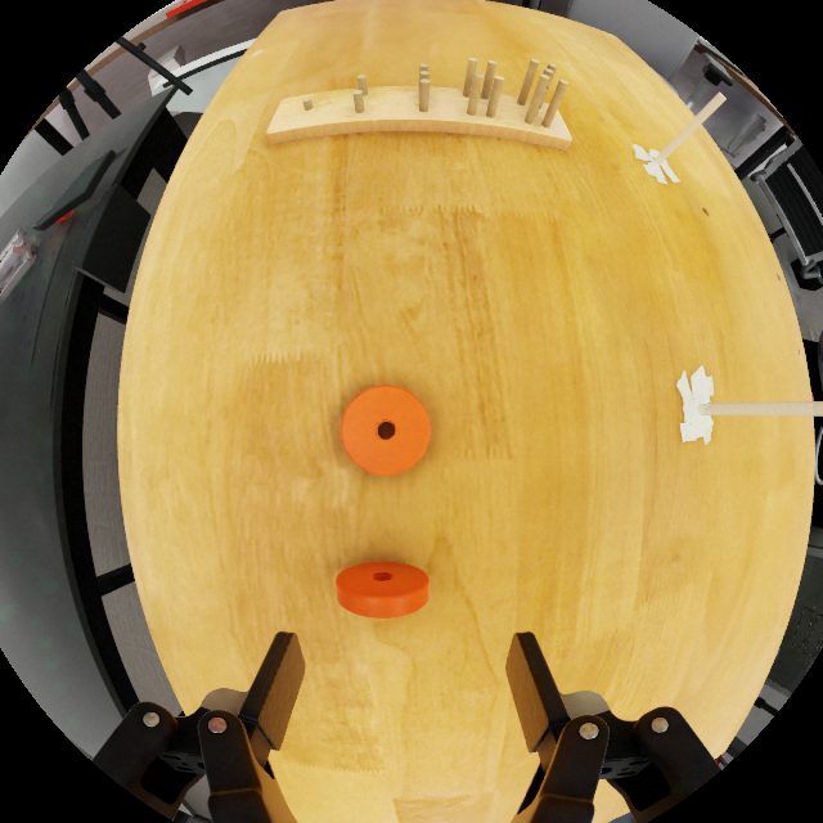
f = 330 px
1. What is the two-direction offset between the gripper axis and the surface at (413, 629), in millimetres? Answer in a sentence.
To line the gripper up with the surface at (413, 629) in its own frame, it should move 3 mm to the right and 31 mm down.
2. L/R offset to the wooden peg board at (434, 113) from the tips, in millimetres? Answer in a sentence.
Seen from the wrist camera, the wooden peg board at (434, 113) is offset from the fingertips by 17 mm to the right.
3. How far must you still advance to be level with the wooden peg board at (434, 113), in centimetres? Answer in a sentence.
Looking down the gripper's axis, the fingertips are behind the wooden peg board at (434, 113) by 9.3 cm.
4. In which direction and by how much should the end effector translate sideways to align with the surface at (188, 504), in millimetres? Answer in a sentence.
To line the gripper up with the surface at (188, 504), it needs to move 114 mm to the left.
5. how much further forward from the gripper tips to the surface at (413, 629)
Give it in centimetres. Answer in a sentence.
Along where the gripper points, the separation between its tips and the surface at (413, 629) is 3.6 cm.
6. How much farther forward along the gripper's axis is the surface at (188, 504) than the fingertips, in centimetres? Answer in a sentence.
The axial distance from the jaws to the surface at (188, 504) is 4.7 cm.
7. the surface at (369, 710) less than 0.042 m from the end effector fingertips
No
